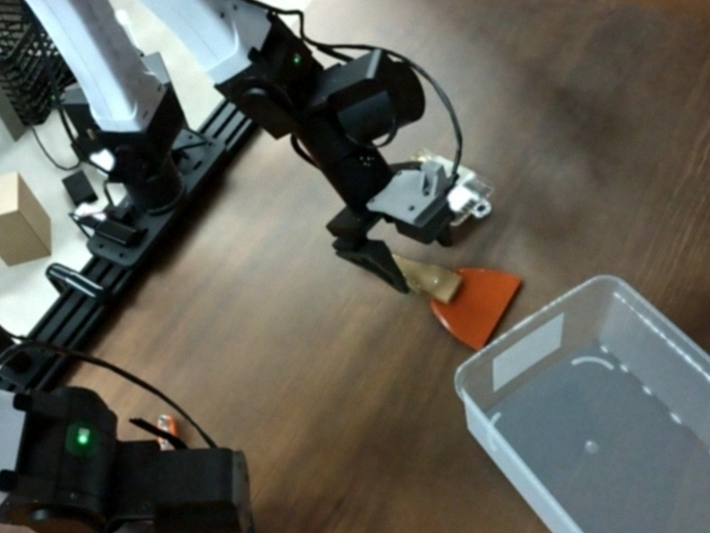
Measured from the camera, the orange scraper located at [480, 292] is 82.8 centimetres away.
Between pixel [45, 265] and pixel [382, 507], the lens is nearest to pixel [382, 507].
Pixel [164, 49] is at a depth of 227.7 centimetres.
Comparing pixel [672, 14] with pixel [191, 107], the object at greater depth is pixel [191, 107].
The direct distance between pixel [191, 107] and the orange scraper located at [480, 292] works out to 149.2 centimetres.
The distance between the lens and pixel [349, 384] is 79.3 centimetres.
